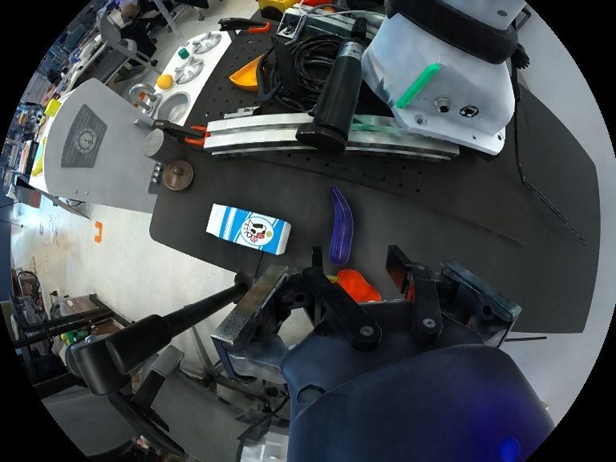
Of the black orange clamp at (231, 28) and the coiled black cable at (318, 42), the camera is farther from the black orange clamp.
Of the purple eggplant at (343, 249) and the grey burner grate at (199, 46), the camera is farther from the grey burner grate.
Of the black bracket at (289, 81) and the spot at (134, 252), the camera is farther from the spot at (134, 252).
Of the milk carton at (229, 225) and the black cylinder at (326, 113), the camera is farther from the milk carton.
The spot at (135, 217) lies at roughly 106.7 cm from the camera.
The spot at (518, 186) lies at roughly 25.4 cm from the camera.
